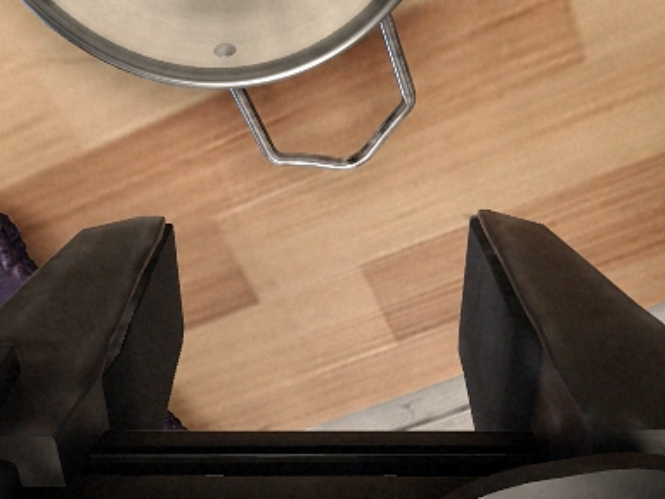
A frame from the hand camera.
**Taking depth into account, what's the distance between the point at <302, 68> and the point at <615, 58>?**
Approximately 0.083m.

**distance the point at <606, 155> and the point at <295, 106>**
Approximately 0.083m.

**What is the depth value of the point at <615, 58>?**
Approximately 0.180m.

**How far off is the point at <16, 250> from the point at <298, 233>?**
Approximately 0.078m.

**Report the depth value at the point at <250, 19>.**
Approximately 0.161m.

